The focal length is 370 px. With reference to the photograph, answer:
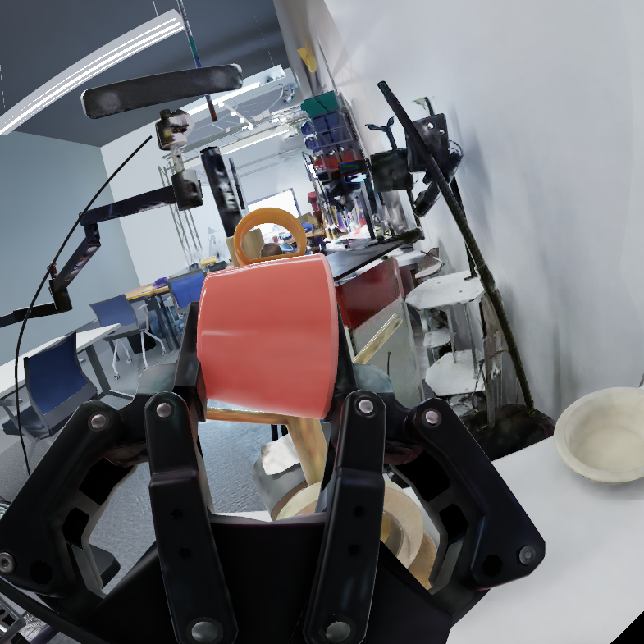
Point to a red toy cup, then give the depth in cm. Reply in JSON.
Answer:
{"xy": [262, 316], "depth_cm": 10.3}

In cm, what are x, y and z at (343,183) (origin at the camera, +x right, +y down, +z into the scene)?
(13.1, -74.4, 190.1)

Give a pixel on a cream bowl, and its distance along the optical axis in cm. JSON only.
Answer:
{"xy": [587, 440], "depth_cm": 36.7}

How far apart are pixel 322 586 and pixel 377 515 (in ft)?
0.064

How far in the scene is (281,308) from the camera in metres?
0.104

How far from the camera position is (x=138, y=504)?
1498 millimetres

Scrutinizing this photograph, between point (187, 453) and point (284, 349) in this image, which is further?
point (284, 349)

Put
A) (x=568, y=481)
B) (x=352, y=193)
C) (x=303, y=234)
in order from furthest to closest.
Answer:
1. (x=352, y=193)
2. (x=568, y=481)
3. (x=303, y=234)

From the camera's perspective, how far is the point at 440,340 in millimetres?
1589

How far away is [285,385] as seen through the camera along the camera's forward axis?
0.105 metres

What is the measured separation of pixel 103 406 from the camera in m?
0.085

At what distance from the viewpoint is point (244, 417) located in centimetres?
23.8

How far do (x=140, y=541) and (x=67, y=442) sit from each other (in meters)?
1.634

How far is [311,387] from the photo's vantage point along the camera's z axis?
106 millimetres

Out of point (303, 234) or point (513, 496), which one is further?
point (303, 234)

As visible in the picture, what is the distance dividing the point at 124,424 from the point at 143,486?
195.3 centimetres

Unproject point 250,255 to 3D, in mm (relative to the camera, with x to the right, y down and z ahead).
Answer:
(-42, -39, 211)

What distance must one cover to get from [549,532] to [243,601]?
0.368m

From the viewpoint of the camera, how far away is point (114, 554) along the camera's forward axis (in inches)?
45.98
